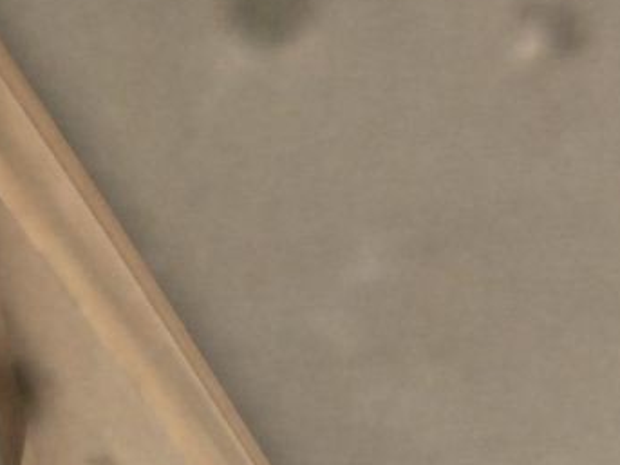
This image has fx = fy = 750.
Say the depth of pixel (73, 60). In inches, please.
The depth is 3.9 in.
How far does the camera sit from pixel (105, 167), in inches?
4.3 in or so.
How much distance separates the camera from pixel (295, 53), in inches?
Depth: 4.0 in.
How much distance lies between pixel (18, 140) and pixel (73, 60), point to point, in inches?
That's roughly 0.5 in.
Can you tell how far pixel (105, 225) is from the camera, in inches?
4.3 in, roughly.
depth of pixel (18, 140)
In inches, please.
Approximately 3.9 in.
I'd like to know the distance between pixel (293, 78) and pixel (105, 225). In inches, please.
That's roughly 1.4 in.
